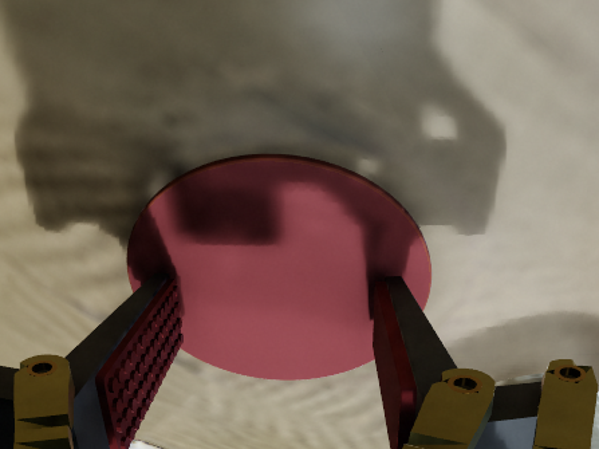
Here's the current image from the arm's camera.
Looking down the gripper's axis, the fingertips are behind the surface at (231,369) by 1.5 cm.
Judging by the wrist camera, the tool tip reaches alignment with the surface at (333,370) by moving down.
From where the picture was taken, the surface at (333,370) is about 16.9 cm away.
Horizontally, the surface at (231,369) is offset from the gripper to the left.
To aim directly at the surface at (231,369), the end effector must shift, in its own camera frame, down.
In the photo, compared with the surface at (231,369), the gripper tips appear higher.
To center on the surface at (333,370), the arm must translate right.
